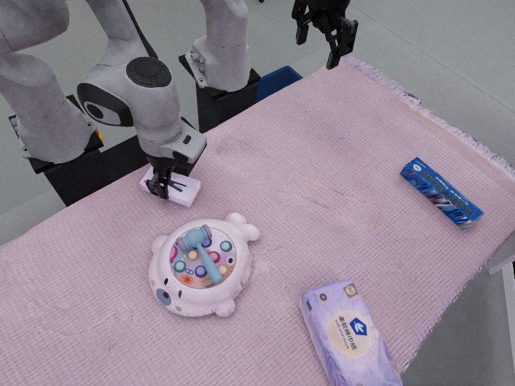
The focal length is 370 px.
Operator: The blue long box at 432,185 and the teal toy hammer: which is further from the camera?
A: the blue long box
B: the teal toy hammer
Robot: A
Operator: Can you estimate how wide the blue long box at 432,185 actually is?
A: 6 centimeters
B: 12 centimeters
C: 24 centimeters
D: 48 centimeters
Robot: A
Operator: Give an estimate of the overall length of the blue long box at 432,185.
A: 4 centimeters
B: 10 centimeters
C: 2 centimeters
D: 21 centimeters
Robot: D
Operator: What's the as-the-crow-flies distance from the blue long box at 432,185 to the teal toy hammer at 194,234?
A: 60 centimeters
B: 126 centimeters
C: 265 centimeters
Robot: A
